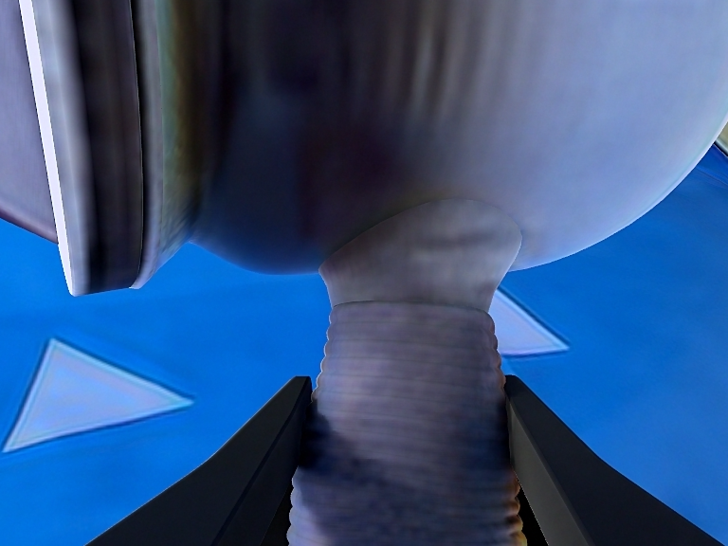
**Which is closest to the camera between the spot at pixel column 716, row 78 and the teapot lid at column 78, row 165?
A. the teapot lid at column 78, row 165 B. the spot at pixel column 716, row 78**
A

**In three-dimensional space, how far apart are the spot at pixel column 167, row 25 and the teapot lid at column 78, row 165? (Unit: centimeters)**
1.7 cm.

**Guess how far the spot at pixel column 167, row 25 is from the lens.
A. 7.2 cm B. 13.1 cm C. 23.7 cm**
A

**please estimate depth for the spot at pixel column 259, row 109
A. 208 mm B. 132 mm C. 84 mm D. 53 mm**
C

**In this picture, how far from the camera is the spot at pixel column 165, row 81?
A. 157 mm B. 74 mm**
B

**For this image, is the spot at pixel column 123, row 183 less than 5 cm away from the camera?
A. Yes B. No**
B

